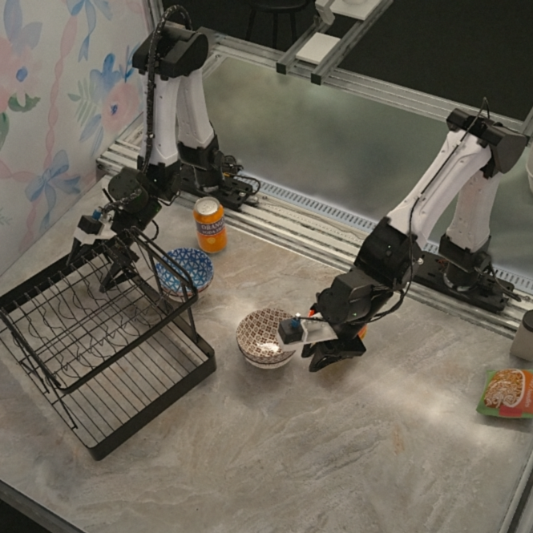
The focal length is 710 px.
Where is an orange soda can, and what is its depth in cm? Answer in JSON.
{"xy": [207, 218], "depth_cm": 144.4}
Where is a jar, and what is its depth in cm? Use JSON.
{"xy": [520, 347], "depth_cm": 130.4}
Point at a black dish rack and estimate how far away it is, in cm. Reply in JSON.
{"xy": [34, 288], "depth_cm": 117.4}
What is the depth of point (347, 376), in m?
1.326
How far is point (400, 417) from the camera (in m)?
1.268
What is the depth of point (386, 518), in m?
1.159
